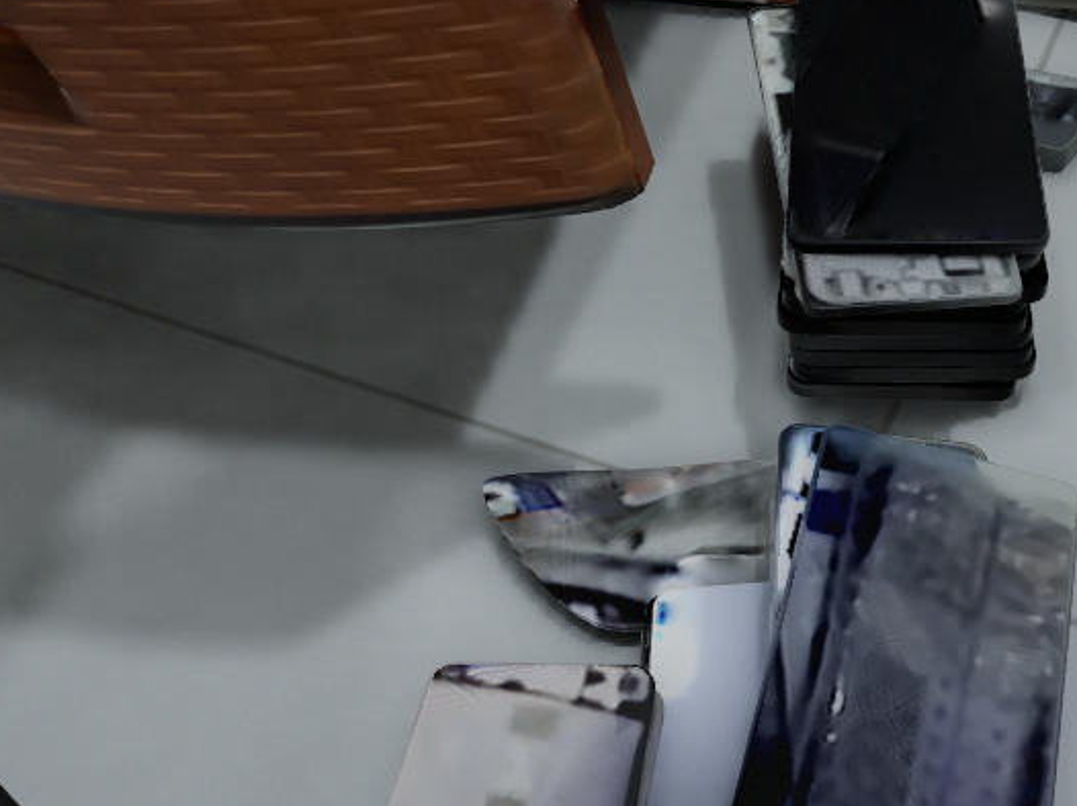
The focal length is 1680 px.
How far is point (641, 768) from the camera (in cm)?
49.9
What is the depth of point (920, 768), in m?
0.487
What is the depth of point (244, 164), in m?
0.528
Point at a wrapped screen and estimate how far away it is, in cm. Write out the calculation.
Pixel: (895, 539)
Opposite edges: (776, 621), (1064, 691)
Apparent size = sqrt((1064 - 776)^2 + (691 - 621)^2) = 296 px
Actual size: about 8.8 cm
Depth = focal length * actual size / apparent size = 1680 * 8.8 / 296 = 49.9 cm
